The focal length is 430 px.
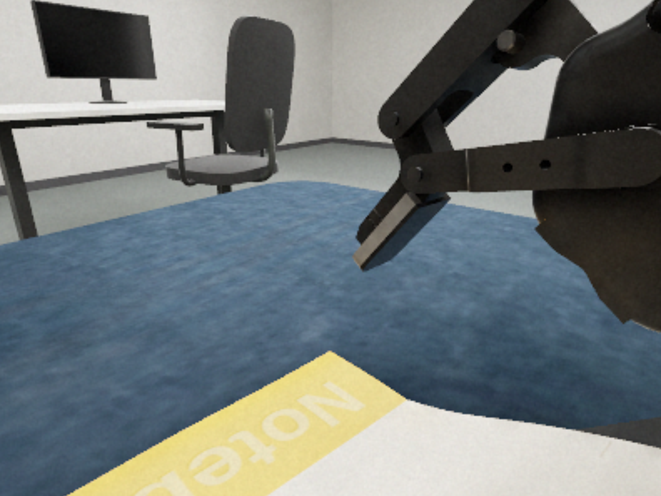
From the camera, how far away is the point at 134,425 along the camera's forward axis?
15.9 cm

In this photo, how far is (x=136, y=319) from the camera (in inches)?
8.95

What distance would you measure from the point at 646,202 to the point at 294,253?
24.3 cm

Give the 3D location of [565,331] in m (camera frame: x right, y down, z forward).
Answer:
(0.120, 0.043, 0.216)

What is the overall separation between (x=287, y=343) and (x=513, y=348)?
0.355 feet

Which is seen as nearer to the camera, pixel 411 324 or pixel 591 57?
pixel 591 57

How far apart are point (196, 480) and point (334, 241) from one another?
23.1cm

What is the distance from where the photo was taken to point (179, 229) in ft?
1.197

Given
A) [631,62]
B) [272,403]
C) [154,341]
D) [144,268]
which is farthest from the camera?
[144,268]

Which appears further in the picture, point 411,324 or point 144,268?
point 144,268

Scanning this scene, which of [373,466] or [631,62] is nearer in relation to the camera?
[631,62]

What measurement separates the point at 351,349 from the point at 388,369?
0.022 meters

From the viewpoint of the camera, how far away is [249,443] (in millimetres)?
137

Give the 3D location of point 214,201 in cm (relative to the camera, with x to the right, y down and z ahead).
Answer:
(-12.3, -4.9, 45.2)

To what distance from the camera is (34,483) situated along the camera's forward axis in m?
0.136

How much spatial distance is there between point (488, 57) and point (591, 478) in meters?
0.107

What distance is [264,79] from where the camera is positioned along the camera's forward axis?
6.182 feet

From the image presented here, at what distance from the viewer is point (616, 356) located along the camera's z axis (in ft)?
0.645

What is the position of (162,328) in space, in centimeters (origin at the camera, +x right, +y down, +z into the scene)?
(-8.5, 4.1, 22.0)

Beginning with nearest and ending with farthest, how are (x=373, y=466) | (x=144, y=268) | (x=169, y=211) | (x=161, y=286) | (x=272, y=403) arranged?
(x=373, y=466) < (x=272, y=403) < (x=161, y=286) < (x=144, y=268) < (x=169, y=211)

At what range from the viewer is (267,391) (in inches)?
6.45

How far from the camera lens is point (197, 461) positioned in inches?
5.15

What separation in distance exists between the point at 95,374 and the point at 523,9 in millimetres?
203
